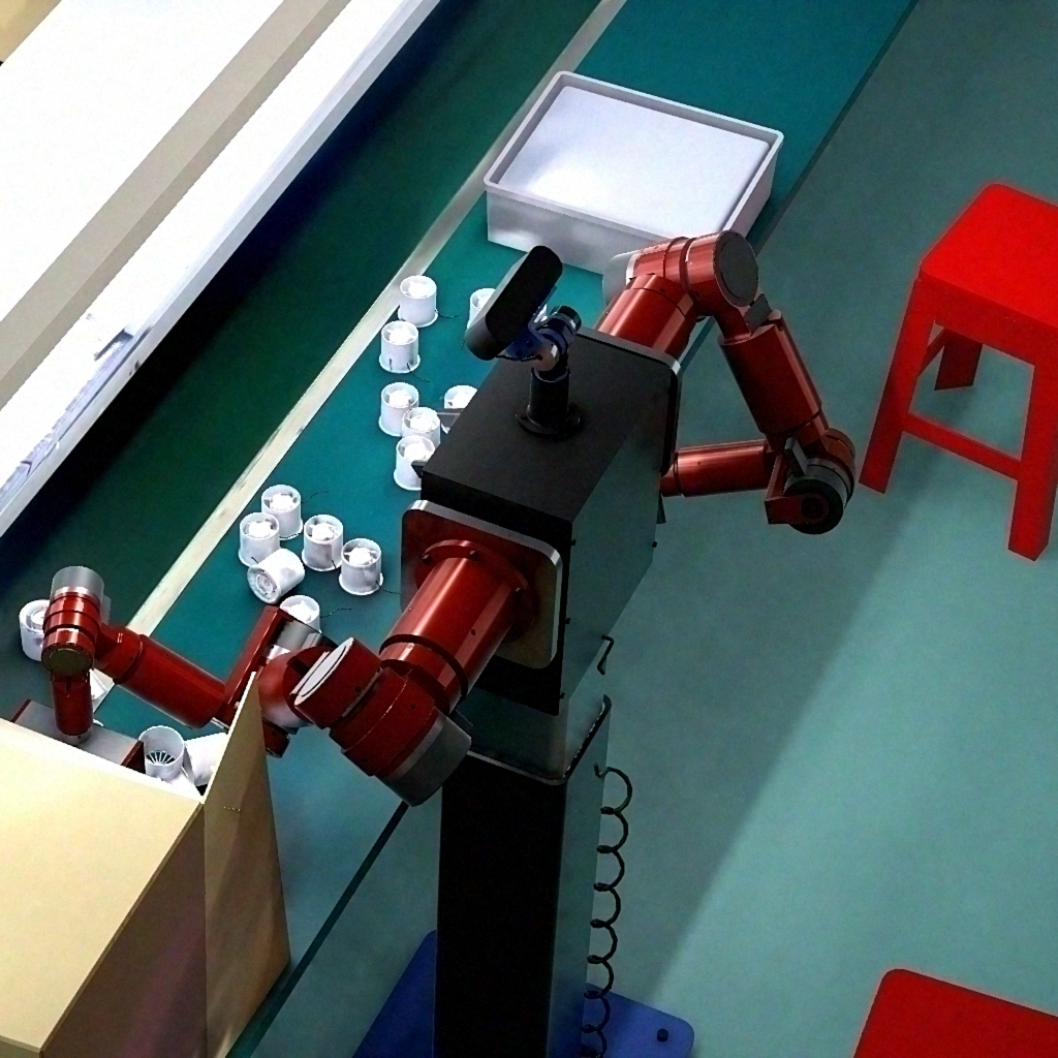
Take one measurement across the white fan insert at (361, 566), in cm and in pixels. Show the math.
Physical span ≈ 7.3 cm
Edge pixels: (361, 538), (361, 594)
Span in pixels = 594 - 538 = 56 px
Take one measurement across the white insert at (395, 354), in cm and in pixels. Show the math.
Physical span ≈ 5.8 cm
Edge pixels: (379, 358), (418, 350)
Span in pixels = √((418 - 379)² + (358 - 350)²) = 40 px
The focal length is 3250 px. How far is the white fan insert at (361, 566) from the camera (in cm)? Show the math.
Distance = focal length · physical span / span in pixels = 3250 · 7.3 / 56 = 423.7 cm
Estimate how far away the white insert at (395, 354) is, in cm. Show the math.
Distance = focal length · physical span / span in pixels = 3250 · 5.8 / 40 = 471.2 cm
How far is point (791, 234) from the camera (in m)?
5.928
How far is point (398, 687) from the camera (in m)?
3.418
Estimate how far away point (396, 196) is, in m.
4.806
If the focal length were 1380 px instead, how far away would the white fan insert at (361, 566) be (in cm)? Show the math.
Distance = focal length · physical span / span in pixels = 1380 · 7.3 / 56 = 179.9 cm
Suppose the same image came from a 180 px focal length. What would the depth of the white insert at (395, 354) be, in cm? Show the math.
Distance = focal length · physical span / span in pixels = 180 · 5.8 / 40 = 26.1 cm
